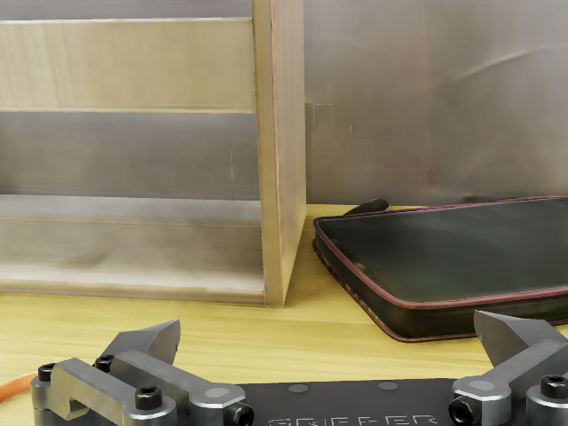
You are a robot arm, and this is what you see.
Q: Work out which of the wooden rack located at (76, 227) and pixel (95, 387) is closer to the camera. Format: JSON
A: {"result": "pixel (95, 387)"}
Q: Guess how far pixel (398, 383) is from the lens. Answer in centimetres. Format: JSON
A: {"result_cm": 14.0}
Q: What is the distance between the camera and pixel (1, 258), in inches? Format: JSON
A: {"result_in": 20.6}
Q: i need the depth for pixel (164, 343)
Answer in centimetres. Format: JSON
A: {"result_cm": 19.5}
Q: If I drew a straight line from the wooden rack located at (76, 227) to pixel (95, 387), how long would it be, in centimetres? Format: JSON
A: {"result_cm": 47.3}
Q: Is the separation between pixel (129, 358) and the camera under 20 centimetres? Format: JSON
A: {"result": true}
